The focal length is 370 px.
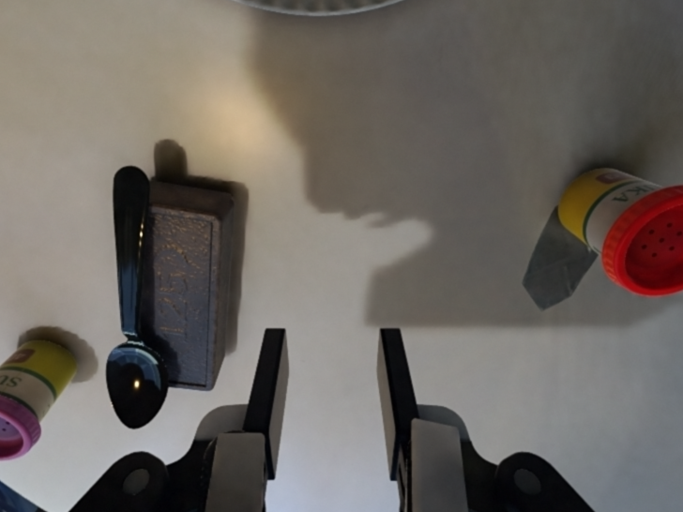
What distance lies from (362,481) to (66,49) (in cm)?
37.3

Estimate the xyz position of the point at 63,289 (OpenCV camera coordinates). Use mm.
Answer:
(-176, 20, 235)

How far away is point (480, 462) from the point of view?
0.304ft

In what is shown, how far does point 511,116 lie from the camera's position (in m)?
0.187

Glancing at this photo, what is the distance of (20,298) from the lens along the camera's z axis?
23.8 cm

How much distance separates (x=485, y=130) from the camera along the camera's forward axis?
19.0cm

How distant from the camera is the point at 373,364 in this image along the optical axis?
10.74 inches

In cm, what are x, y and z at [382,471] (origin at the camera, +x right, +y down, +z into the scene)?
(3.5, 18.3, 33.7)

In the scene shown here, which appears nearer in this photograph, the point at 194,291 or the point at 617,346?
the point at 194,291

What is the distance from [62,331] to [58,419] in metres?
0.094

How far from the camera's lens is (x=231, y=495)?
0.238 ft

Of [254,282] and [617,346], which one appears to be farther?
[617,346]

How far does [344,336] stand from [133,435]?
197mm

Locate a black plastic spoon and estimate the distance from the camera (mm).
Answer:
[126, 384], 228 mm

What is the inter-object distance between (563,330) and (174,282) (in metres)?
0.249

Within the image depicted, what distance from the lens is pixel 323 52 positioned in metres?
0.170

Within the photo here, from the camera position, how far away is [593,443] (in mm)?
322

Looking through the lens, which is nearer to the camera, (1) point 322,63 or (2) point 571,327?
(1) point 322,63
